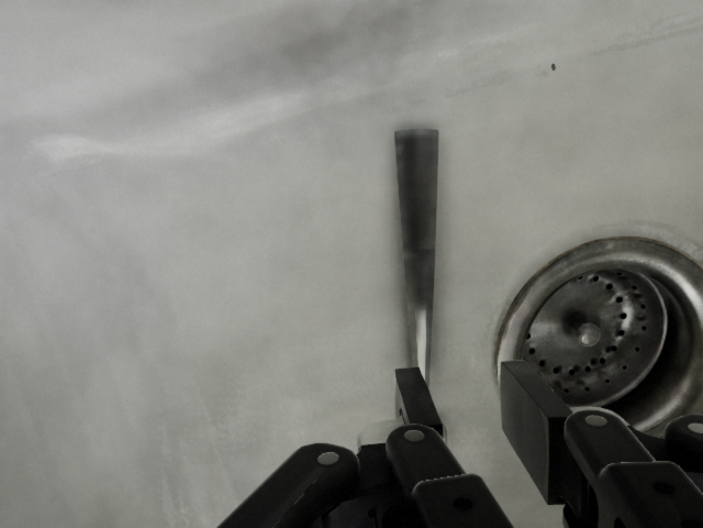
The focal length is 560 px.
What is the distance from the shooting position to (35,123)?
0.22 m

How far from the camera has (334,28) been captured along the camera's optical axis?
21.8cm

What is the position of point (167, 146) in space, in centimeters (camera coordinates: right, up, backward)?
(-7.9, 5.0, -24.2)

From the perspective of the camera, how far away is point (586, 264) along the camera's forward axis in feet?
0.85

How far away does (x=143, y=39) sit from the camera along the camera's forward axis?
7.56 inches

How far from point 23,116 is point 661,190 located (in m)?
0.27

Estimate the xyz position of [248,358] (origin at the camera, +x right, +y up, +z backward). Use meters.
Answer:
(-0.048, -0.044, -0.262)

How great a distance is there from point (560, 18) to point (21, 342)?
25.6 centimetres

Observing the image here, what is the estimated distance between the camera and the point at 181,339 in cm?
25.9

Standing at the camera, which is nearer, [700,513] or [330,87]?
[700,513]

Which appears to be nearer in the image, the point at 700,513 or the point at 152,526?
the point at 700,513

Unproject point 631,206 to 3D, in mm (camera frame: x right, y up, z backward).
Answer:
(126, 26, -255)

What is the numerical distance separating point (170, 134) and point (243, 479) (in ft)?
0.54

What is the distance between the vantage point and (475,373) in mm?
267

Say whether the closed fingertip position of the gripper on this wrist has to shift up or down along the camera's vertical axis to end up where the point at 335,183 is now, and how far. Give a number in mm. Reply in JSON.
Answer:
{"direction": "up", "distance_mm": 73}

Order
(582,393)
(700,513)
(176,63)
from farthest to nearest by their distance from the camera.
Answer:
1. (582,393)
2. (176,63)
3. (700,513)

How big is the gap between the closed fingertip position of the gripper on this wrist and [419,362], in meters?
0.09

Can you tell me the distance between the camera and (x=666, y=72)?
245 millimetres

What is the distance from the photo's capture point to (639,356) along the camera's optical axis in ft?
0.98

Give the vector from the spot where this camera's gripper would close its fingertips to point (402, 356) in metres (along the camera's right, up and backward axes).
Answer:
(-0.007, -0.006, -0.101)

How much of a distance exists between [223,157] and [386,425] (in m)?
0.15

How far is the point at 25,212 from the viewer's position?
23.1cm

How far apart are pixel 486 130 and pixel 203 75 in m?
0.12

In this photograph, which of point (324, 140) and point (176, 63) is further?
point (324, 140)

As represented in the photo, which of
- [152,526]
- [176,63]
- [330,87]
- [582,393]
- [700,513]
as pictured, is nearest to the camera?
[700,513]

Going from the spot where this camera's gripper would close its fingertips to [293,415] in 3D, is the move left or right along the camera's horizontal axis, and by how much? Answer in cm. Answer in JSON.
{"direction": "left", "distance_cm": 5.9}

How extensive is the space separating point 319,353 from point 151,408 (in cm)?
8.0
